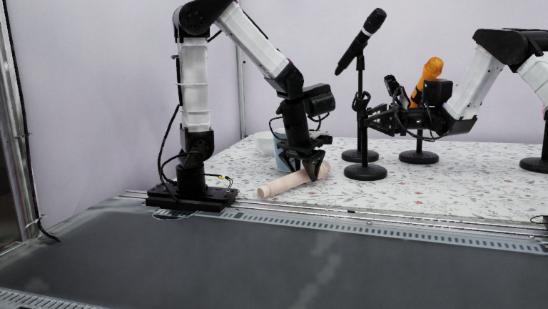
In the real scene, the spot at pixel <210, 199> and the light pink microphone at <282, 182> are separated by 7 in, point to point.
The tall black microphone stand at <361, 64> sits 48 in from the camera.
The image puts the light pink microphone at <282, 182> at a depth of 39 in.
